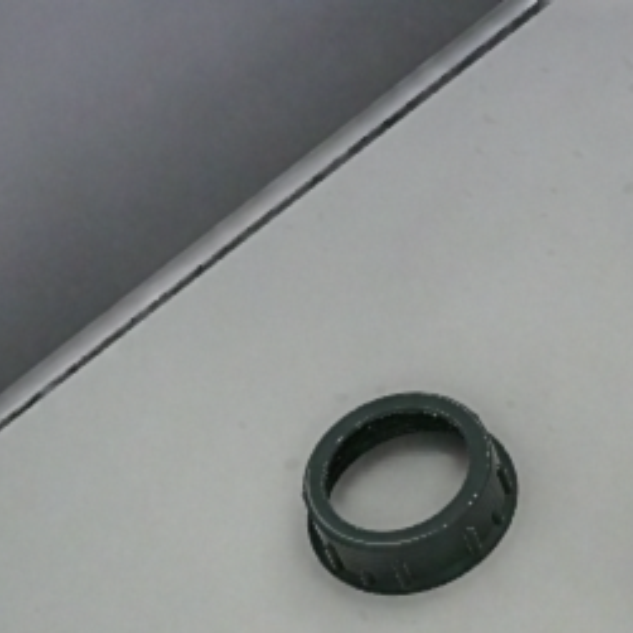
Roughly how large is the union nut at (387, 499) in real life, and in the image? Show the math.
Actual size ≈ 6.9 cm
Edges: (307, 526), (511, 458)
Size in pixels = √((511 - 307)² + (526 - 458)²) = 215 px
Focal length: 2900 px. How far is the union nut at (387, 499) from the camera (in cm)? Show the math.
Depth = focal length × actual size / size in pixels = 2900 × 6.9 / 215 = 93.1 cm
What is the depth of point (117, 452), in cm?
96.9
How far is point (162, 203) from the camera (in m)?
1.056
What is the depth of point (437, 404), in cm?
91.9
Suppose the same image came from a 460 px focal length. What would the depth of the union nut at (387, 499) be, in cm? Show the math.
Depth = focal length × actual size / size in pixels = 460 × 6.9 / 215 = 14.8 cm
